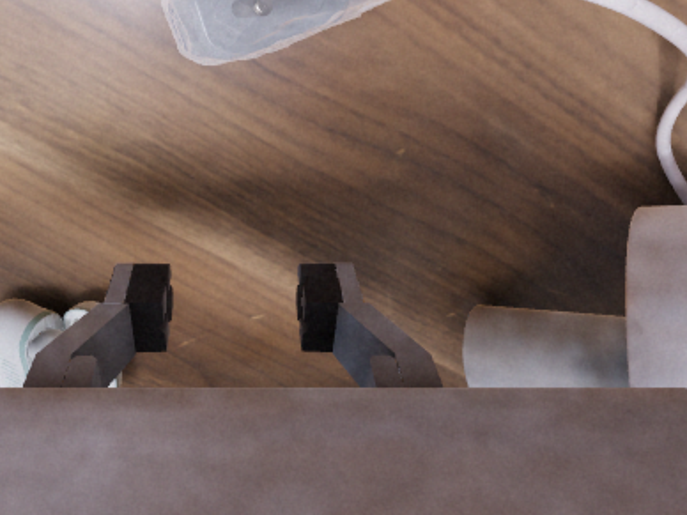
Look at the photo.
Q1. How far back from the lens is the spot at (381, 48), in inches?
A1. 6.9 in.

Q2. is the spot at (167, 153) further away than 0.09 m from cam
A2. Yes.

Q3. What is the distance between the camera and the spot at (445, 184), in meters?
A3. 0.219 m.

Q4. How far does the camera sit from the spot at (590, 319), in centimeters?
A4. 23.1 cm.

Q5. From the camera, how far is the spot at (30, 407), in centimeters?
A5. 9.4 cm.

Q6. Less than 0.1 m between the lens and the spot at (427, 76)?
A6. No.

